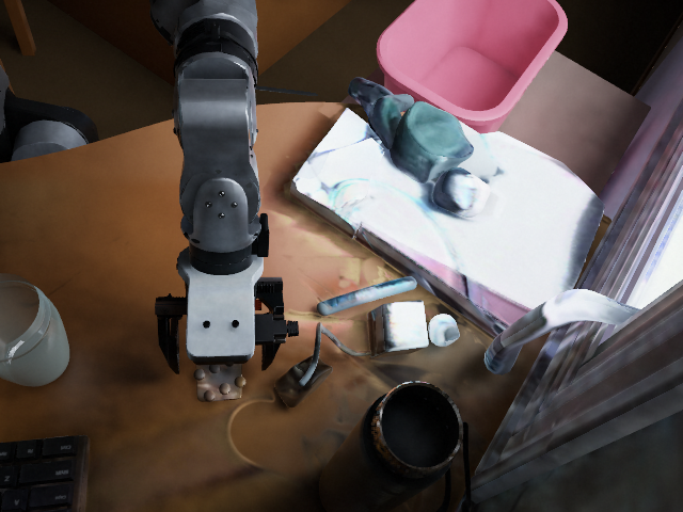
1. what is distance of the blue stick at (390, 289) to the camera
Around 62.8 cm.
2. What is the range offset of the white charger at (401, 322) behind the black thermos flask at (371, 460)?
The white charger at (401, 322) is 22.1 cm farther back.
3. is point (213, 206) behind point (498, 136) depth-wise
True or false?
false
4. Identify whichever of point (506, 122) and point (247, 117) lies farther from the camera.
It's point (506, 122).
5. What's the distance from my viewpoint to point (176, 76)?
It's about 43.3 cm away.
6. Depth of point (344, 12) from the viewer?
Looks like 198.1 cm.
